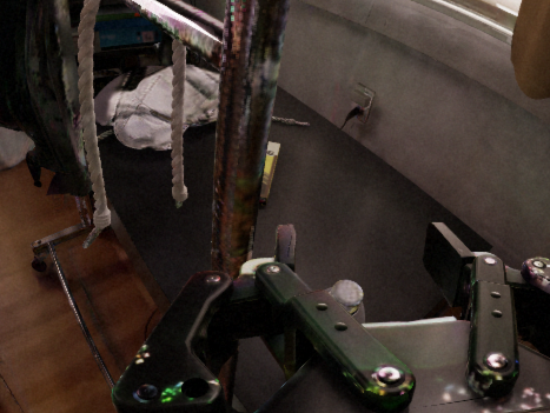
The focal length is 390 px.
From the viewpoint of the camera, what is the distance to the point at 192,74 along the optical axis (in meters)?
0.84

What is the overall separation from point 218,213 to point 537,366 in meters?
0.16

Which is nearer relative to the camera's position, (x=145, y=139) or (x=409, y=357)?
(x=409, y=357)

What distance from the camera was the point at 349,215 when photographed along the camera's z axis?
2.280ft

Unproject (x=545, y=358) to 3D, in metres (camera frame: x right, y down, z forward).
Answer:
(0.067, 0.039, 0.074)

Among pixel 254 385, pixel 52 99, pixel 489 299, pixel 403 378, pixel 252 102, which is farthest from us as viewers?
pixel 52 99

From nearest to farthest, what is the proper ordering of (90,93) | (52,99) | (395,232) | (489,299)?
(489,299) → (90,93) → (52,99) → (395,232)

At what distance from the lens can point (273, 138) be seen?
33.40 inches

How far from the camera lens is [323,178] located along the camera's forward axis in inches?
30.16

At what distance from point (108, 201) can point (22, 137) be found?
0.99 meters

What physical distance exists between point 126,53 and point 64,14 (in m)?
1.28

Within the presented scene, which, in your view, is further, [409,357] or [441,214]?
[441,214]

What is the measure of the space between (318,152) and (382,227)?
9.37 inches

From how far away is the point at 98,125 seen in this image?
807mm

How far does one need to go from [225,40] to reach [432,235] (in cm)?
11.8

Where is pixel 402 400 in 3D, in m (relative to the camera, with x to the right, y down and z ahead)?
(0.024, 0.038, 0.065)

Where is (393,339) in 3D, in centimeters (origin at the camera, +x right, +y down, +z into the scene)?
(3.0, 3.3, 8.9)

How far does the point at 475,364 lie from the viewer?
0.229 ft

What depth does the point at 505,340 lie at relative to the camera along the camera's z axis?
74 millimetres

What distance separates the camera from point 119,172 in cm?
70.1

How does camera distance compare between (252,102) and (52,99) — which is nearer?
(252,102)

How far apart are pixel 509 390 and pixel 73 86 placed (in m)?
0.66

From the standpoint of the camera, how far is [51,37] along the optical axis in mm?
449
